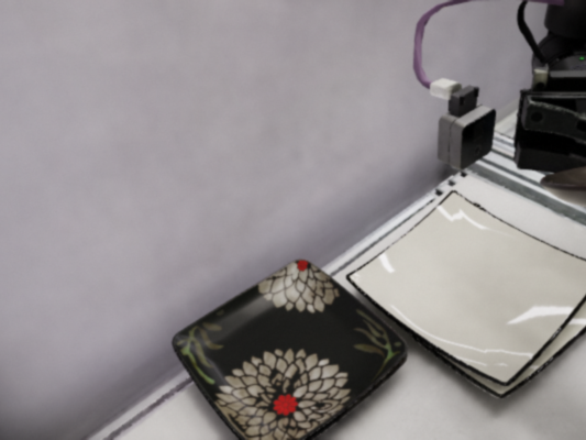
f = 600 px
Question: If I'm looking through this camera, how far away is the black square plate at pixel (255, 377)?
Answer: 24.7 inches

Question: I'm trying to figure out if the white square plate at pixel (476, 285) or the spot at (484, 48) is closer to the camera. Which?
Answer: the white square plate at pixel (476, 285)

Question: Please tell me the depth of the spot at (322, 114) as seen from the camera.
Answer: 28.1 inches

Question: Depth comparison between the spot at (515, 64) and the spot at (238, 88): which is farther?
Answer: the spot at (515, 64)

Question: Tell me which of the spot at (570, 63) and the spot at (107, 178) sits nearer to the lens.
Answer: the spot at (570, 63)

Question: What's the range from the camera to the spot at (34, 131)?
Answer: 19.5 inches

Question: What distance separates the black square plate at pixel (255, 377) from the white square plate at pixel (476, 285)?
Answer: 10.9 inches

